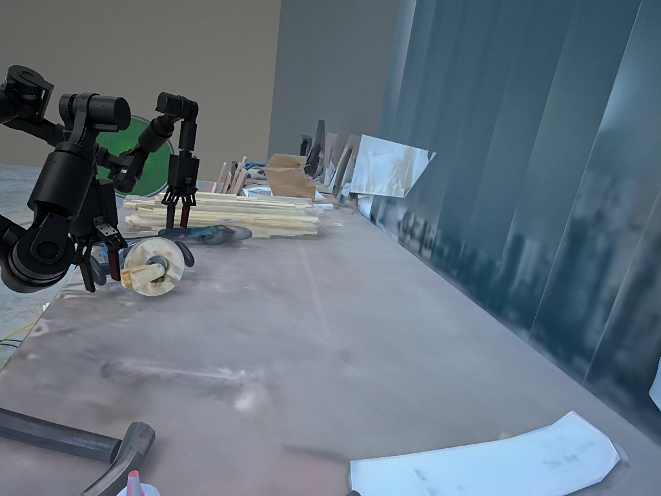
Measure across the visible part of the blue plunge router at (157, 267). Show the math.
Physical span ≈ 16.0 cm
Edge pixels: (155, 237), (159, 294)
Span in the image = √((159 − 155)² + (294 − 237)²) = 57 px
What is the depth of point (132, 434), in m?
0.607
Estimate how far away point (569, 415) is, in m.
0.852
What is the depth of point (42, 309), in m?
2.340
